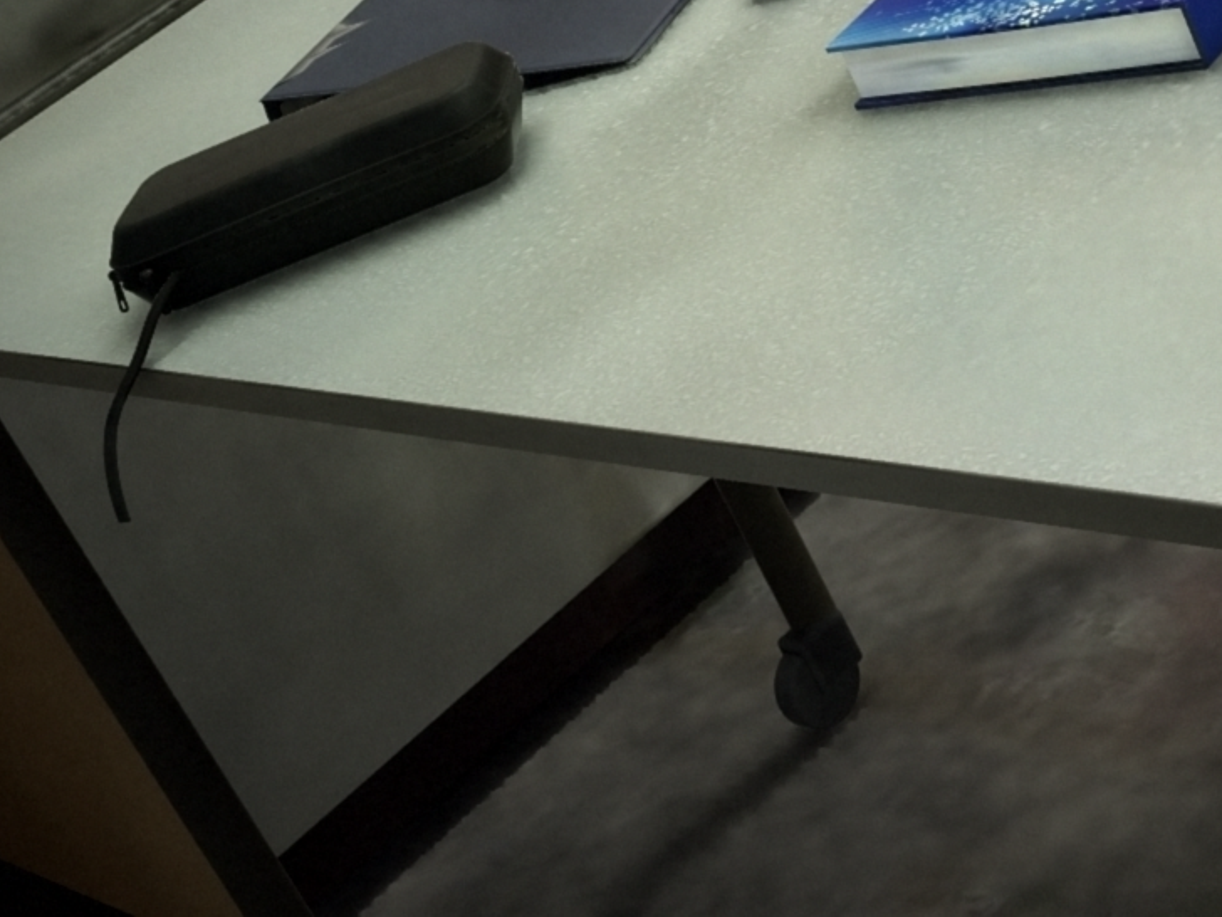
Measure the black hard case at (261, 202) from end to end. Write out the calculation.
Physical size ≈ 24.0 cm
Endpoints: (109, 266), (521, 94)
Size in the image = sqrt((521 - 109)^2 + (266 - 94)^2) = 446 px
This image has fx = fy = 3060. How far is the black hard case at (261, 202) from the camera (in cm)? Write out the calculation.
Distance from the camera = focal length * physical size / size in the image = 3060 * 24.0 / 446 = 164.7 cm
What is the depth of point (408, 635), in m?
2.566
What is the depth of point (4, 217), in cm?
196.7
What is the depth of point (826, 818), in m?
2.395
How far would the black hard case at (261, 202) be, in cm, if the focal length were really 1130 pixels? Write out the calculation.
Distance from the camera = focal length * physical size / size in the image = 1130 * 24.0 / 446 = 60.8 cm
